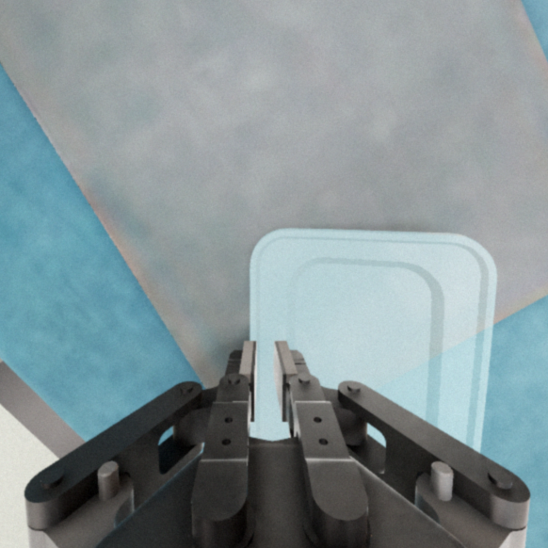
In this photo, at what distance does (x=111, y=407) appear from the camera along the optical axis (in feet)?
0.613

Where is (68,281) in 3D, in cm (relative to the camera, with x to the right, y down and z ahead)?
(-11.6, 0.3, 16.8)

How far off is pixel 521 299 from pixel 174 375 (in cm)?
20.3

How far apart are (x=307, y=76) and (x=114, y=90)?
10.0cm

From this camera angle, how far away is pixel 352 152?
0.530 ft

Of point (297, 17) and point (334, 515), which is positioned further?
point (297, 17)

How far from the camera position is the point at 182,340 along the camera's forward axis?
17.8 centimetres

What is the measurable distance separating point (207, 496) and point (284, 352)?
0.292ft

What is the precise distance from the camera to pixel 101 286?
17.0cm

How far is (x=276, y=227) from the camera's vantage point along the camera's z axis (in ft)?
0.550

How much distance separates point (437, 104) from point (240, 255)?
13.2 centimetres

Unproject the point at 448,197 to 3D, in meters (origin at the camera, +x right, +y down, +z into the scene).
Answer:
(0.094, -0.043, 0.171)

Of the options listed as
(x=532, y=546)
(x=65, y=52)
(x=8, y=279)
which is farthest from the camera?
(x=532, y=546)

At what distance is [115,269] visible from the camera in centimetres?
16.9

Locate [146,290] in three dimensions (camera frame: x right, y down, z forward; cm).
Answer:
(-7.2, 0.8, 17.0)

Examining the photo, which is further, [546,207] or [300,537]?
[546,207]

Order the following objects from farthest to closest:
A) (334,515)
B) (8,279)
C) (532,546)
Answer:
(532,546) > (8,279) > (334,515)

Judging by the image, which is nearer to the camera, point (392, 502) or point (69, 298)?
point (392, 502)

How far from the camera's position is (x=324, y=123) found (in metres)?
0.157

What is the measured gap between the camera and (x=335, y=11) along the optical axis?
14.5 cm

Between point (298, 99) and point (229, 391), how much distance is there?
0.467 feet

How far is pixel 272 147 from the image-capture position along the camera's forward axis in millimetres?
158

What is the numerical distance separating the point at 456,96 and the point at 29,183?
0.761 ft
